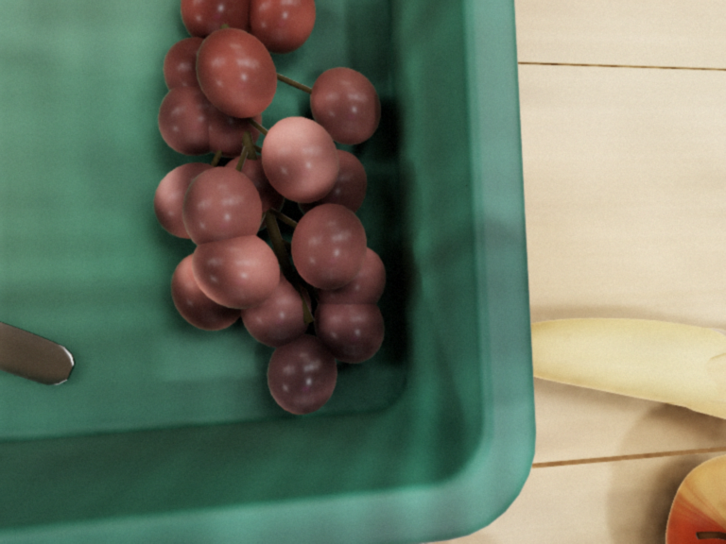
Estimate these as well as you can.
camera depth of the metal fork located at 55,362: 186 mm
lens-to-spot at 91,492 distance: 142 mm
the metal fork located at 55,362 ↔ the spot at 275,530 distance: 102 mm
